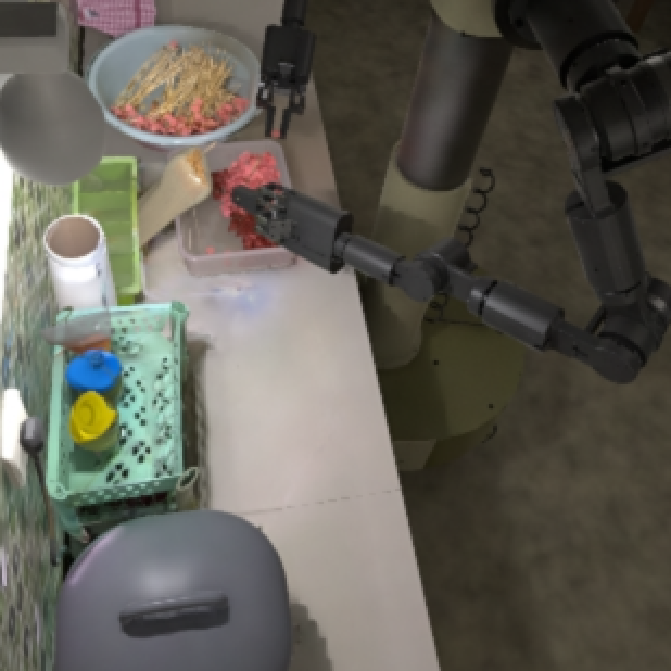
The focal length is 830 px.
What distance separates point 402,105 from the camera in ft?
9.594

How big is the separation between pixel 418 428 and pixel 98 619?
38.66 inches

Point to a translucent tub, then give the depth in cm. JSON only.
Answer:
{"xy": [213, 218], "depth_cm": 160.2}

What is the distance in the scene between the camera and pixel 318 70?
9.740ft

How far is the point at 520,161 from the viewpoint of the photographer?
284.4 centimetres

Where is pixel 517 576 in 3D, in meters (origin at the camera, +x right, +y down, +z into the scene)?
(0.450, 0.574, 2.109)

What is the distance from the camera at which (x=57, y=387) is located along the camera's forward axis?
117.3 centimetres

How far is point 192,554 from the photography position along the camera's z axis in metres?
1.062

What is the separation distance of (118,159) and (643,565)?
1.606 m

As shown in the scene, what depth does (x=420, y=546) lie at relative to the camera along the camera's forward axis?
2120mm

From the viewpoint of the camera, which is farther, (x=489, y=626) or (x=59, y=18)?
(x=489, y=626)

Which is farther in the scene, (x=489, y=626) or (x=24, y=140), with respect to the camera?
(x=489, y=626)

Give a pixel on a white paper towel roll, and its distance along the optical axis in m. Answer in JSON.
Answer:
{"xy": [68, 239], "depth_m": 1.226}

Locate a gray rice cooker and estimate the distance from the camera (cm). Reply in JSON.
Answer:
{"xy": [218, 626], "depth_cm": 102.2}

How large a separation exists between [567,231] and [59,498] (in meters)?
2.030

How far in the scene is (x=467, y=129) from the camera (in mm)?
1319

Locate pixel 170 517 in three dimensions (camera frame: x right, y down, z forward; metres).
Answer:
(-0.208, 0.226, 1.113)

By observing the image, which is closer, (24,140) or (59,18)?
(59,18)

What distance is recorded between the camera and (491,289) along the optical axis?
1122mm

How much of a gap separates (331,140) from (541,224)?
0.765 meters
